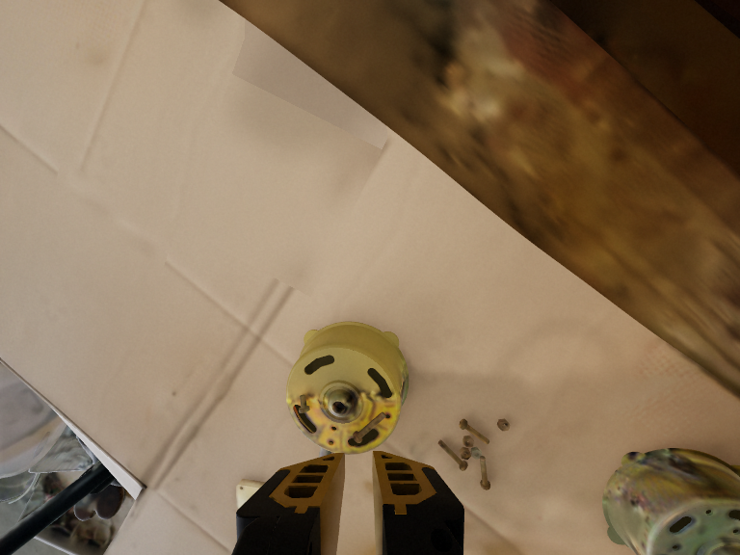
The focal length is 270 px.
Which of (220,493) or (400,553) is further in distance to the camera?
(220,493)

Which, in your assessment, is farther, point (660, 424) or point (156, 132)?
point (156, 132)

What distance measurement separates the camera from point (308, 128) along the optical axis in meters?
0.182

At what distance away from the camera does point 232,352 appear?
0.703ft

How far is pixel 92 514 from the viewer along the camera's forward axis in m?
0.857

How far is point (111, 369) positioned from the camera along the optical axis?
23.5 centimetres

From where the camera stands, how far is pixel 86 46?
198 millimetres

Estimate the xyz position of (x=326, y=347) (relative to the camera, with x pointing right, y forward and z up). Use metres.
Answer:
(-0.027, 0.167, -0.043)

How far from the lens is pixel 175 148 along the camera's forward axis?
0.651 feet

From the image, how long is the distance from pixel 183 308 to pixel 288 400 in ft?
0.382

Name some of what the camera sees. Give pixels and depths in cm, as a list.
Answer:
- gold motor housing [341, 372]: 16.8 cm
- black pole [76, 490]: 58.4 cm

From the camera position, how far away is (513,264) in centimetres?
17.4

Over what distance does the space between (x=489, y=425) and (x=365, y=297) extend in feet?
0.409

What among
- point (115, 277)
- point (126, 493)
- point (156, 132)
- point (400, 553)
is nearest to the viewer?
point (400, 553)

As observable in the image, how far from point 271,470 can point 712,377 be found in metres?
0.311

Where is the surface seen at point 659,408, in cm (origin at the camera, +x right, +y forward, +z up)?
(18.3, 17.3, -8.3)

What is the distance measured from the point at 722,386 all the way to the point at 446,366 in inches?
6.39

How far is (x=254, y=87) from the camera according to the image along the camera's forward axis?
18.4 centimetres
